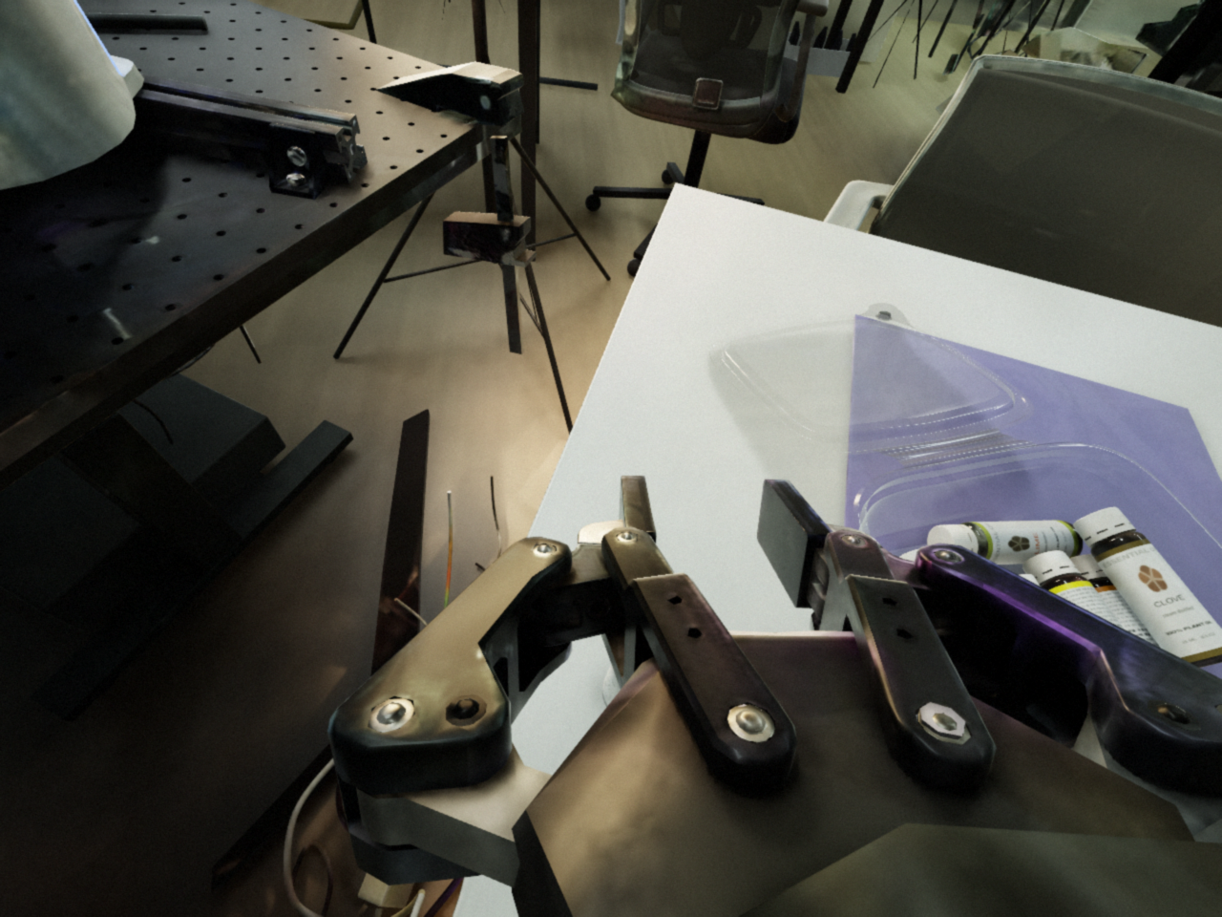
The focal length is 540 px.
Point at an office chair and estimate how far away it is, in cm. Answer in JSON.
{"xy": [743, 40], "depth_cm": 115.1}
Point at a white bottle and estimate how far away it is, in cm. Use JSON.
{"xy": [1196, 629], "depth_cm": 24.7}
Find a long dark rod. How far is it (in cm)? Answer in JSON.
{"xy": [185, 23], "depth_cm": 46.3}
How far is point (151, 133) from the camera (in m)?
0.357
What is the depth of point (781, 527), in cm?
15.0
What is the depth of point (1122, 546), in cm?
27.0
